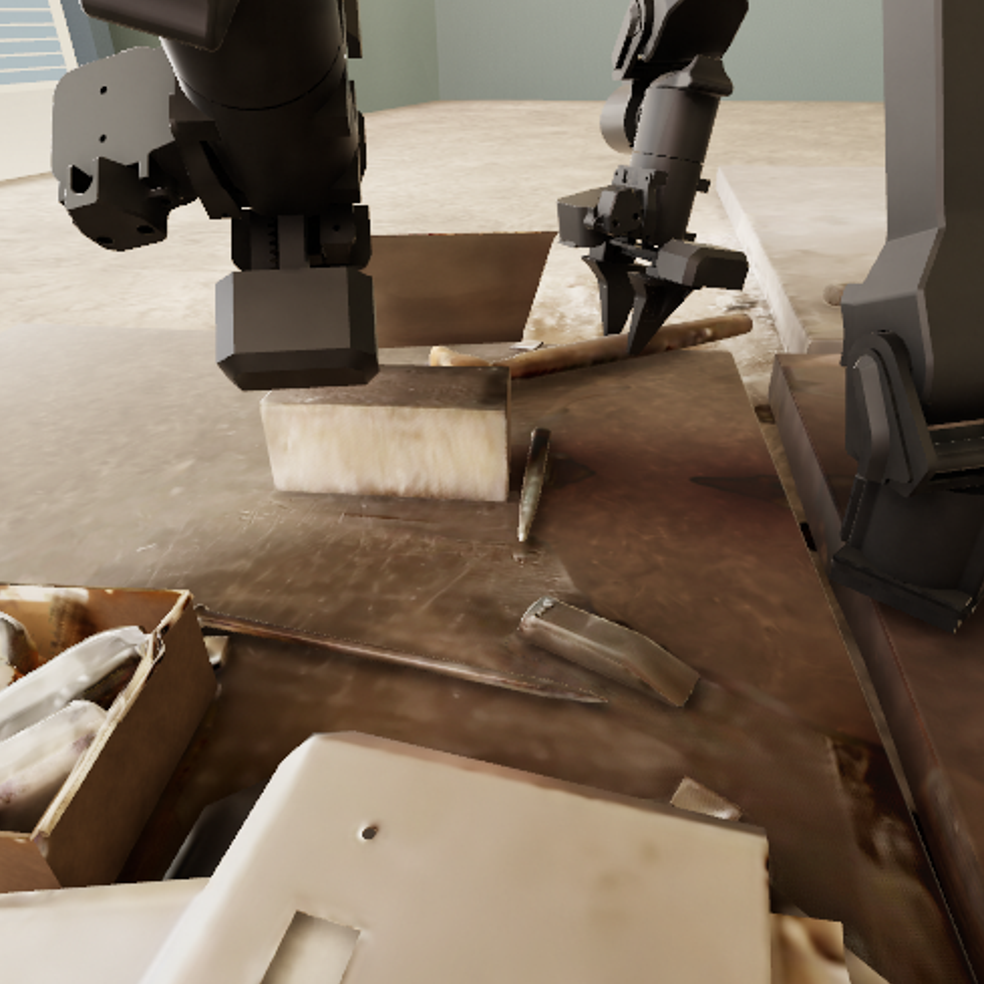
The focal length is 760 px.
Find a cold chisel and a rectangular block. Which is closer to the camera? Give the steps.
Cold chisel: at (602, 657), depth ≈ 34.1 cm
Rectangular block: at (391, 429), depth ≈ 46.4 cm
Depths: 34.1 < 46.4
Answer: cold chisel
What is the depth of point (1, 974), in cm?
20.9
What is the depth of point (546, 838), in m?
0.234
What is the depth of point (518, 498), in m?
0.484
